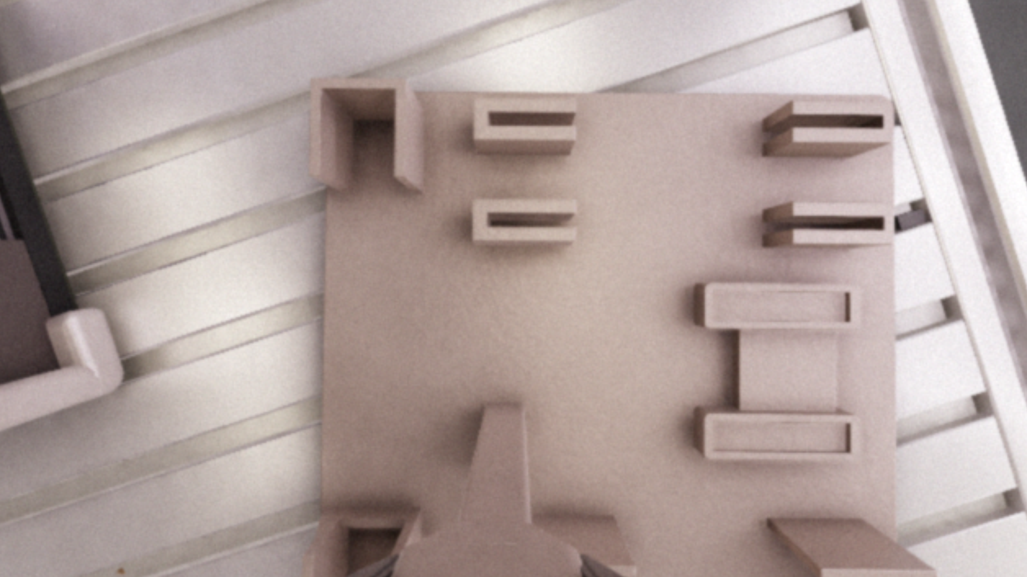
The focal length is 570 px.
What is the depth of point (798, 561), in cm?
21.3
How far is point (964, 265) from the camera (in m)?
0.223
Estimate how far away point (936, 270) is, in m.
0.223
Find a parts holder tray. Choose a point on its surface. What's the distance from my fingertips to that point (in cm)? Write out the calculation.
Where the fingertips would meet: at (484, 576), depth ≈ 10.2 cm
Parts holder tray: at (627, 332), depth ≈ 21.6 cm
Ahead = object depth − fingertip depth = 21.6 − 10.2 = 11.4 cm
Right of the fingertips ≈ 4.9 cm
Down from the fingertips ≈ -3.0 cm
Distance = √(ahead² + right² + down²) = √(11.4² + 4.9² + (-3.0)²) = 12.8 cm
